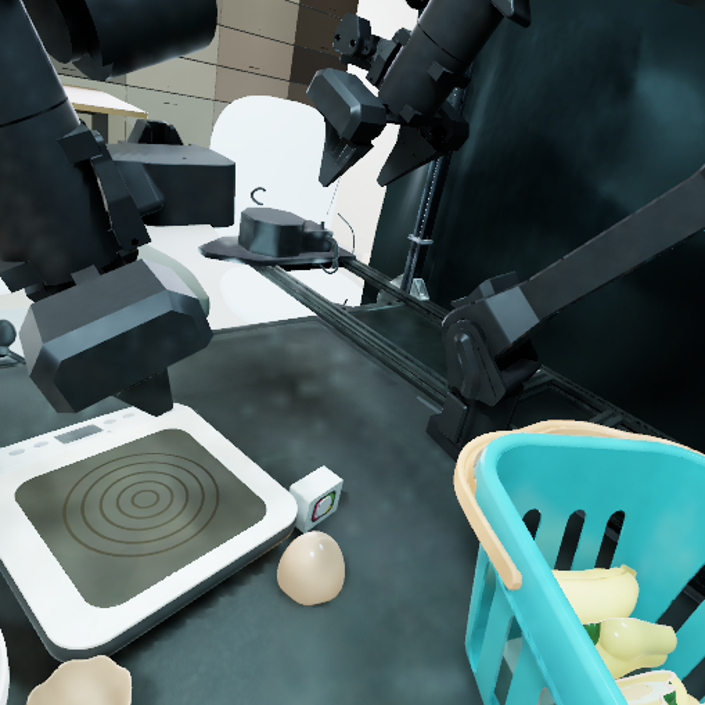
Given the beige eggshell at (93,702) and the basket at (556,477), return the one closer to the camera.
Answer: beige eggshell
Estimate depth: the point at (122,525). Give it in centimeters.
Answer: 32.0
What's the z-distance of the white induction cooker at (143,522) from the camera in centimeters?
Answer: 32.5
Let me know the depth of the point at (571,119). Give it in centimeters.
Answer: 60.8
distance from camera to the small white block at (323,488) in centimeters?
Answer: 38.1
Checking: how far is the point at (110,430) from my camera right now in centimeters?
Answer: 39.6
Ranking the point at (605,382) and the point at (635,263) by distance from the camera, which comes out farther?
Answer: point at (605,382)
